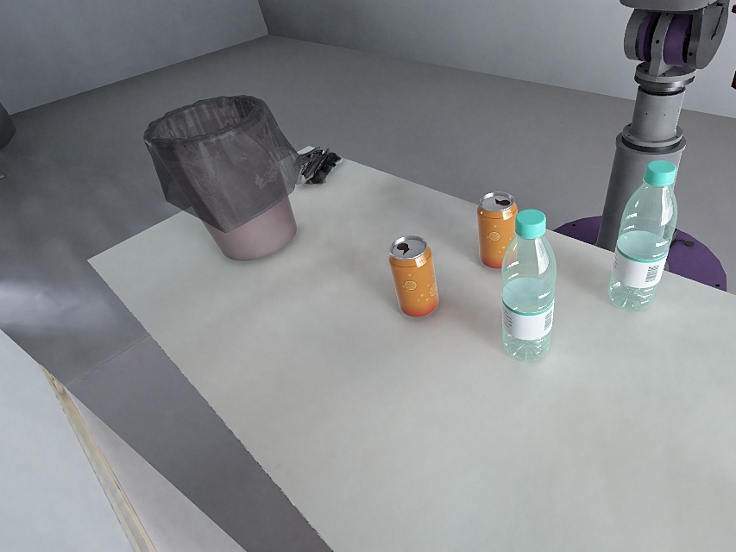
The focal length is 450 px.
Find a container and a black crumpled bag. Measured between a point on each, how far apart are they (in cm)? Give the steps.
Container: pixel (226, 186), depth ≈ 73.2 cm
Black crumpled bag: pixel (311, 175), depth ≈ 105.3 cm
Gap in the image plane ≈ 10.7 cm
Depth gap = 105.3 - 73.2 = 32.1 cm
Total distance = √(gap in the image plane² + depth gap²) = √(10.7² + 32.1²) = 33.8 cm
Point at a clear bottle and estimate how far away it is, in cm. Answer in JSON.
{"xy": [645, 215], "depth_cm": 54.8}
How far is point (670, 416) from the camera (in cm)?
52.7
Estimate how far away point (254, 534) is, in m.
1.231
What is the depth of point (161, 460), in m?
1.438
